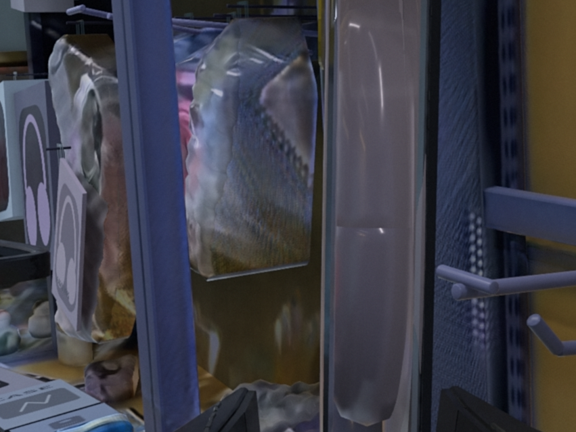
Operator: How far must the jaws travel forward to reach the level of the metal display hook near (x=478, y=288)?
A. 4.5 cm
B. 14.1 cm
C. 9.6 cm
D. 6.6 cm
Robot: B
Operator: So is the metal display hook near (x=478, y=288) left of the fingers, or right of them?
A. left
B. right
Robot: B
